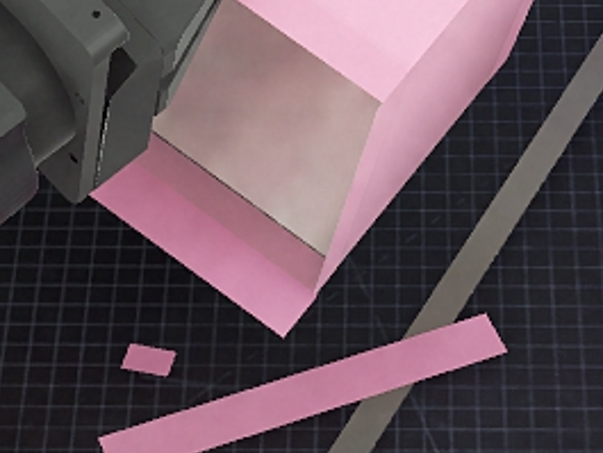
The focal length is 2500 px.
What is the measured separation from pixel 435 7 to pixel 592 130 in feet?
0.89

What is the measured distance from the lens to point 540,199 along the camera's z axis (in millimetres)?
998

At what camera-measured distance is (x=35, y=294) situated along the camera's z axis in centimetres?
97.0

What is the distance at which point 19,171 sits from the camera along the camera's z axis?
0.71 m

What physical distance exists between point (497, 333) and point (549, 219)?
0.06 m

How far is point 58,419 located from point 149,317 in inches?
2.30

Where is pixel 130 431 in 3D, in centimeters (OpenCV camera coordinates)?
(-6.3, 7.5, 92.1)

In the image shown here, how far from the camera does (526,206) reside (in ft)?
3.25

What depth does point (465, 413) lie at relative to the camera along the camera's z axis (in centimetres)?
92.5

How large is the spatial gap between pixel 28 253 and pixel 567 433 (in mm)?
225

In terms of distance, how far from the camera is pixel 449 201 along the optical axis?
1.00m

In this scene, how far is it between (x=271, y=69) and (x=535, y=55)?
0.570 ft

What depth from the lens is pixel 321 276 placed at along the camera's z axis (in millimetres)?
873

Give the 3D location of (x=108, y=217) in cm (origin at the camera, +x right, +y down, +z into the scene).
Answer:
(-7.7, -0.4, 99.7)

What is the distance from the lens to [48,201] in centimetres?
100.4

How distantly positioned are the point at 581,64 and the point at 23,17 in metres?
0.39

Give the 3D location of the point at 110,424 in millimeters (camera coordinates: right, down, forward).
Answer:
(-71, 73, 926)

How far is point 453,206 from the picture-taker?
99.6 centimetres
